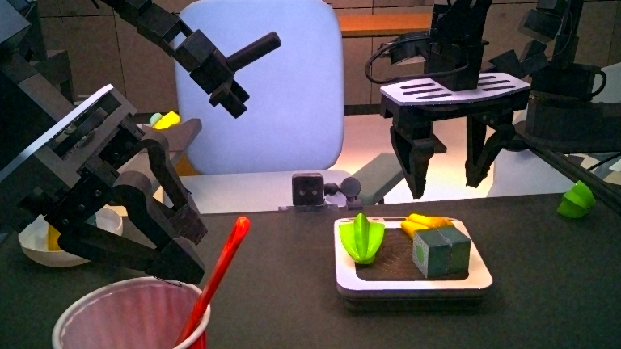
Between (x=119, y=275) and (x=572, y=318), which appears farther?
(x=119, y=275)

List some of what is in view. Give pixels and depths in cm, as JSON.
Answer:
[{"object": "dark green block", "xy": [462, 241], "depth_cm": 53.8}]

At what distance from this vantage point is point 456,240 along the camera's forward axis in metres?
0.54

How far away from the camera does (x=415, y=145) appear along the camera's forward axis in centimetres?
51.2

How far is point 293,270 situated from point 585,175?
0.49 m

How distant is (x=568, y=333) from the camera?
51.4 centimetres

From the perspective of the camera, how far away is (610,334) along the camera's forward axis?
0.51 metres

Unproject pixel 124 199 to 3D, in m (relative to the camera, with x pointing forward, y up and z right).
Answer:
(0.281, -0.013, -0.095)

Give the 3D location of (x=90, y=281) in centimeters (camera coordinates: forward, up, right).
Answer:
(61.5, -12.0, -24.7)

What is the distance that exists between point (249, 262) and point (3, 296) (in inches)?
10.49

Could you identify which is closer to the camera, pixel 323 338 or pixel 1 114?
pixel 1 114

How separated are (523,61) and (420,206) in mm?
274

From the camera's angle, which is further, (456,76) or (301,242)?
(301,242)

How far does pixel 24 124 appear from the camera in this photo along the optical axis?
296 millimetres

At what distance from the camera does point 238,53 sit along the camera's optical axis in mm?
776

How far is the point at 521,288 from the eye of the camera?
583 millimetres

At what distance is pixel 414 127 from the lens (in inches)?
20.08

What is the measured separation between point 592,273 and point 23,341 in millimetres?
593
